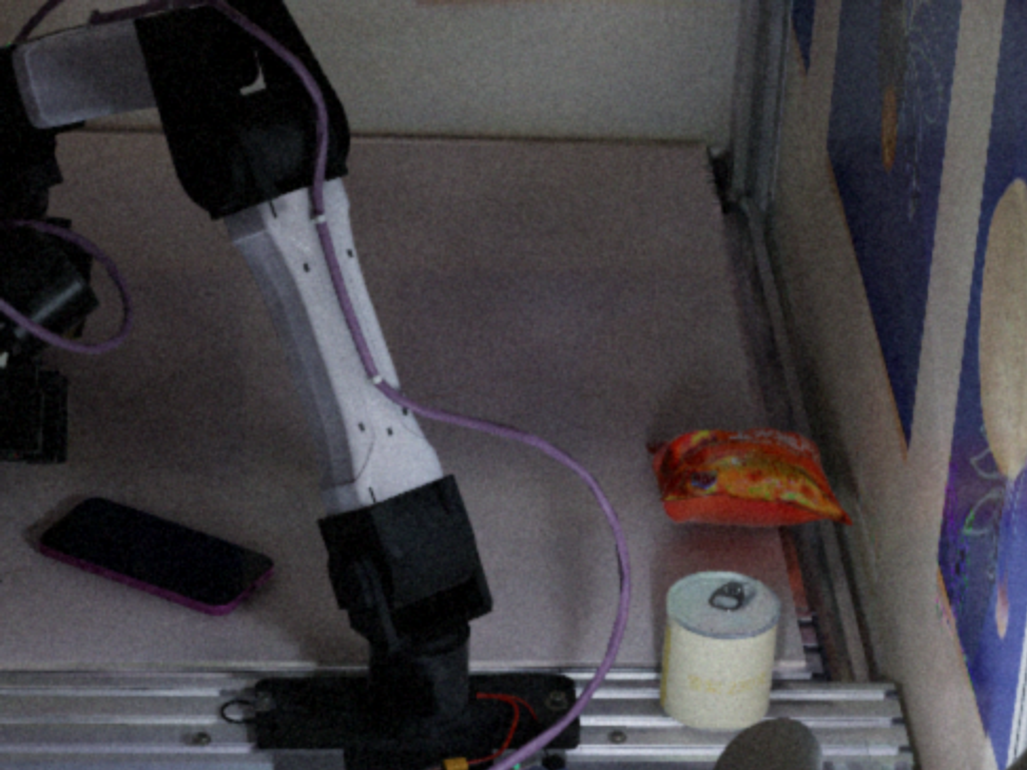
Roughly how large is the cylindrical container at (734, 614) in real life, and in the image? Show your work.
True size ≈ 10.0 cm
Opposite edges: (713, 727), (725, 572)
Size in pixels = √((725 - 713)² + (727 - 572)²) = 155 px
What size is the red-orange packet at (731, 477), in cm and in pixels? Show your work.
True size ≈ 11.5 cm
Opposite edges: (656, 477), (826, 477)
Size in pixels = 826 - 656 = 170 px
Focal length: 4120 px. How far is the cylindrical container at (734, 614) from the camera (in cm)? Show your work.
Depth = focal length × true size / size in pixels = 4120 × 10.0 / 155 = 265.8 cm
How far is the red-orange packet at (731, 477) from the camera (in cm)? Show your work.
Depth = focal length × true size / size in pixels = 4120 × 11.5 / 170 = 278.7 cm
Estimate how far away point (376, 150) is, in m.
3.219
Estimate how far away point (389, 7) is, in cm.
319.1
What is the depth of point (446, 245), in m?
3.098
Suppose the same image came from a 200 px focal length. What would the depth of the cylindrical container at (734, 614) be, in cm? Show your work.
Depth = focal length × true size / size in pixels = 200 × 10.0 / 155 = 12.9 cm
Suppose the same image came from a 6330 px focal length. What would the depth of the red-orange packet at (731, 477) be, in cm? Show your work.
Depth = focal length × true size / size in pixels = 6330 × 11.5 / 170 = 428.2 cm
